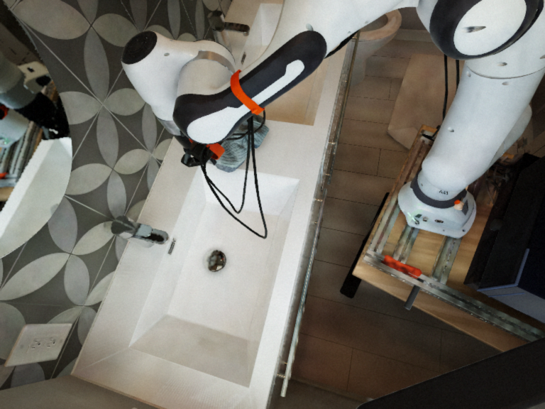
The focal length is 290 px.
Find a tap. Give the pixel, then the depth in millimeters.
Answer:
(156,238), 736 millimeters

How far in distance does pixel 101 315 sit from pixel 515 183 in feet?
4.047

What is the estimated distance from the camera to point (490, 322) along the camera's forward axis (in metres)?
0.795

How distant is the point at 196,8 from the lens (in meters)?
0.967

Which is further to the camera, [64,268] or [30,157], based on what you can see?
[64,268]

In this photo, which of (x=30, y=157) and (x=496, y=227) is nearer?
(x=30, y=157)

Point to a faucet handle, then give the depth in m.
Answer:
[126, 227], 0.708 m

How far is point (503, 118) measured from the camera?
1.583 feet

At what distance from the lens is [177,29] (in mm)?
891

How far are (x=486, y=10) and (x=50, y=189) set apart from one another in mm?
752

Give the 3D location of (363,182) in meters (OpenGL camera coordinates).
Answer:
(0.563, 0.138, -1.784)

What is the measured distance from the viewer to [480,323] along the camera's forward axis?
0.811 meters

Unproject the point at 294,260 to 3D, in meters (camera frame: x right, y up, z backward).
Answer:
(0.058, -0.150, -0.776)

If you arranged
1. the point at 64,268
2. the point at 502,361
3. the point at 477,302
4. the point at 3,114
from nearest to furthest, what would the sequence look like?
the point at 502,361, the point at 3,114, the point at 64,268, the point at 477,302

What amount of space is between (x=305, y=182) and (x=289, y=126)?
0.696 ft

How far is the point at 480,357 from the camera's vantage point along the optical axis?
1.378m

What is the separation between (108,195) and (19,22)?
1.266ft

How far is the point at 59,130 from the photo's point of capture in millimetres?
580

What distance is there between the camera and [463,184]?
21.99 inches
